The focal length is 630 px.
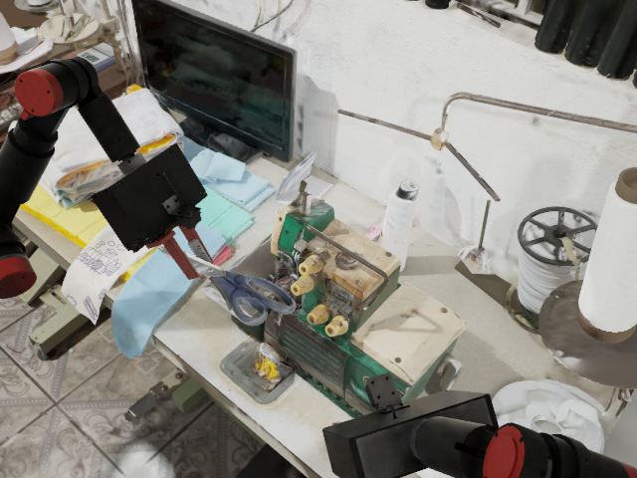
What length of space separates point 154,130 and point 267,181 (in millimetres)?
249

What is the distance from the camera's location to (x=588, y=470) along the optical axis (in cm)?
40.2

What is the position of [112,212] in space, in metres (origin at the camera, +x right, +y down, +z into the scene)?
(-0.265, -0.034, 0.806)

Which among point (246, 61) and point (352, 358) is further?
point (246, 61)

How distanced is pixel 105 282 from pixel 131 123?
0.363 metres

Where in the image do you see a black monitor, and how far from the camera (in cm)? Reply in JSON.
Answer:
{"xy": [255, 103], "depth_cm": 126.4}

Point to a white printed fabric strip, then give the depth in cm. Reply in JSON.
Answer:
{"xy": [102, 270], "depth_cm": 111.2}

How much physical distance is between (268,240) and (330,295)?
0.631ft

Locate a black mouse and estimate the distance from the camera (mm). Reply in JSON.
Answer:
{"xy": [237, 146], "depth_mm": 1343}

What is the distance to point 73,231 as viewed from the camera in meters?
1.161

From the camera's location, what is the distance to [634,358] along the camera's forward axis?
63.4 cm

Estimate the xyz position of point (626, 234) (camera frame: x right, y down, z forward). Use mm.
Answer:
(272, -4, 554)

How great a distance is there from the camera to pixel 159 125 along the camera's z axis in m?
1.276

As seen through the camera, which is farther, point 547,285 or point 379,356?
point 547,285

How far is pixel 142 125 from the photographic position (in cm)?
127.7

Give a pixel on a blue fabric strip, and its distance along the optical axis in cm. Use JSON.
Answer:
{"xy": [151, 305], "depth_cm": 105.6}

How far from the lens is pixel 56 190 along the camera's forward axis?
3.874ft

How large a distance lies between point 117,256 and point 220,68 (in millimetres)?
430

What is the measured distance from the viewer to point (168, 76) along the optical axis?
4.462 feet

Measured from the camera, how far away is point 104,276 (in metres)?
1.106

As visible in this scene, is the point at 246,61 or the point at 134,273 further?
the point at 246,61
